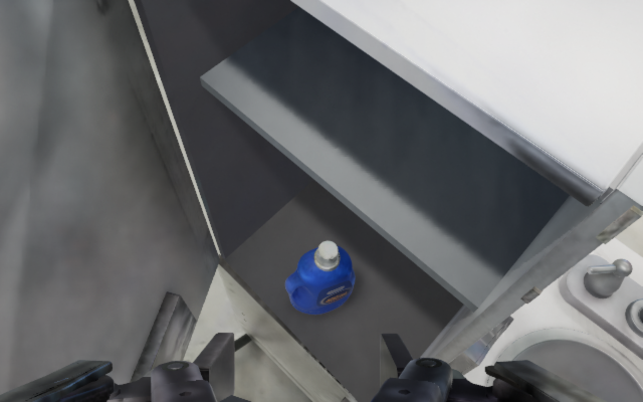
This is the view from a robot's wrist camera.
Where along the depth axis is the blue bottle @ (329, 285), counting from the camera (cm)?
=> around 51.7 centimeters
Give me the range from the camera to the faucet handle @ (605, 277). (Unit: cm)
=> around 49.0 centimeters
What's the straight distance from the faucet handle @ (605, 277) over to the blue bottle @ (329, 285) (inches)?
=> around 10.2 inches
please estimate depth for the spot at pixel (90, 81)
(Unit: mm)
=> around 268 millimeters
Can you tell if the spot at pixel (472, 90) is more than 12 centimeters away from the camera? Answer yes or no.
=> yes
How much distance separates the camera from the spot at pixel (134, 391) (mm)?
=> around 130 millimeters
